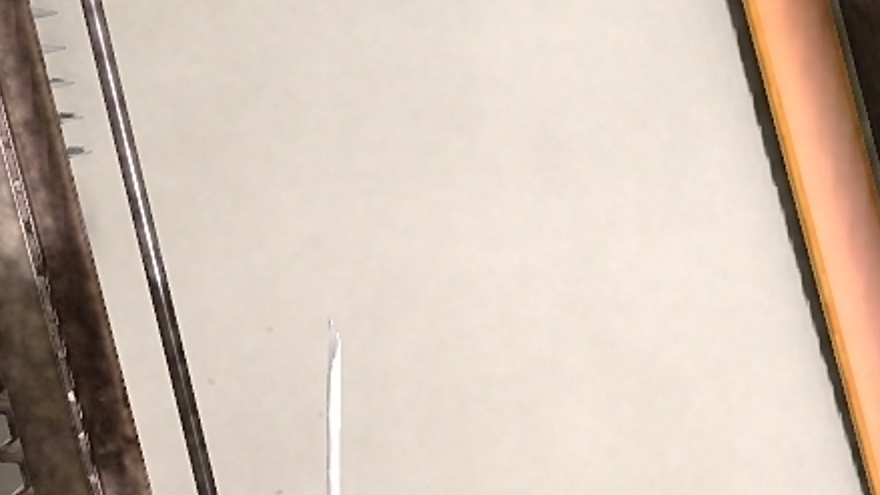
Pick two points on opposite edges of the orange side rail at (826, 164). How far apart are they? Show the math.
Real span ≈ 3.2 cm
Endpoints: (788, 175), (867, 154)
Apparent span = √((867 - 788)² + (175 - 154)²) = 82 px
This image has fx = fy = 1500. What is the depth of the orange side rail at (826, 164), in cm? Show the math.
Depth = focal length · real span / apparent span = 1500 · 3.2 / 82 = 58.5 cm
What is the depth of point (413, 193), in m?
0.621
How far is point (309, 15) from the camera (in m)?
0.607
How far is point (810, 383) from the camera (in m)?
0.631
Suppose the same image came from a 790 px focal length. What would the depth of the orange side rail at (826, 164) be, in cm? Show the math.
Depth = focal length · real span / apparent span = 790 · 3.2 / 82 = 30.8 cm
